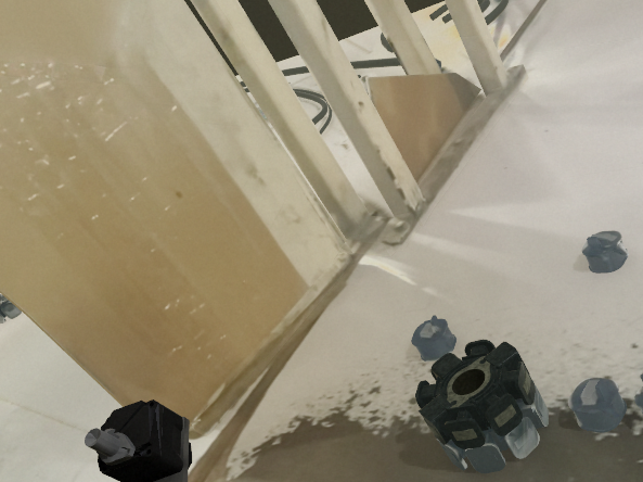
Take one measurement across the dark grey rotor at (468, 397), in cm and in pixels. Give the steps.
Real size ≈ 7.7 cm
Edge pixels: (424, 419), (528, 369)
Size in the image = √((528 - 424)² + (419 - 369)²) = 115 px
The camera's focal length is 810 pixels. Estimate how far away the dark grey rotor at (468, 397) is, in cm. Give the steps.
Distance from the camera = focal length · real size / size in the image = 810 · 7.7 / 115 = 54.2 cm
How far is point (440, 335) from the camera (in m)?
0.662
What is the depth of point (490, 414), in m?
0.519
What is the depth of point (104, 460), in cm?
30.9
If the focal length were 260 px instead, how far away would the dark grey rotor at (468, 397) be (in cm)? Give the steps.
Distance from the camera = focal length · real size / size in the image = 260 · 7.7 / 115 = 17.4 cm
